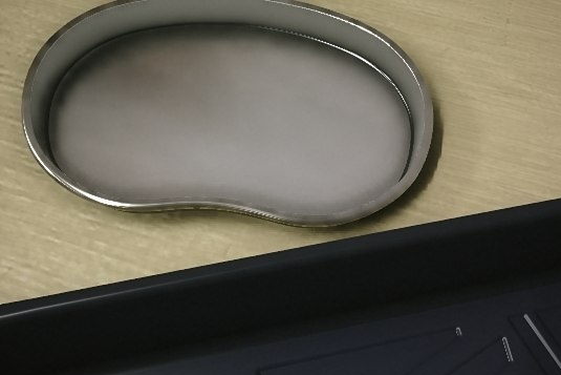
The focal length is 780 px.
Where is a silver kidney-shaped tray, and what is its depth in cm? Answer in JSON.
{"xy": [93, 105], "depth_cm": 39.5}
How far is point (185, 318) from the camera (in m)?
0.32
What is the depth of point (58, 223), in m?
0.37
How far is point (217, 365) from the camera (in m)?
0.34
